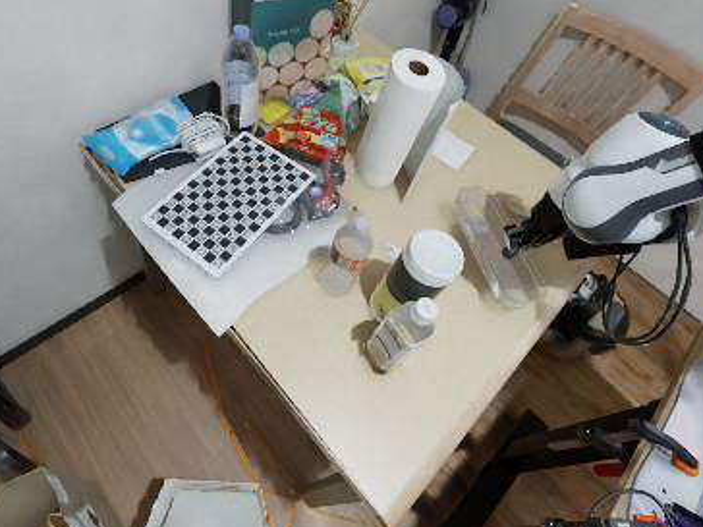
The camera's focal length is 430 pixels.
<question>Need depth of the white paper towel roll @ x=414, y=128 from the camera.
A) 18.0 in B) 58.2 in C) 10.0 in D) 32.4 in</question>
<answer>D</answer>
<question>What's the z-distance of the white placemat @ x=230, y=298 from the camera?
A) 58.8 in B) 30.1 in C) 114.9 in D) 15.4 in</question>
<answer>B</answer>
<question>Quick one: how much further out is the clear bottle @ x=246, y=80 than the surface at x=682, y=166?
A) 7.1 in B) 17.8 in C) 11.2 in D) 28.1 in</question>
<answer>C</answer>
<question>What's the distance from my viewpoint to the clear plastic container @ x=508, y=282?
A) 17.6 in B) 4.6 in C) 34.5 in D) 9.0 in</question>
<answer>C</answer>
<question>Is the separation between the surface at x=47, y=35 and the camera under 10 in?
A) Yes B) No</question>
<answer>B</answer>
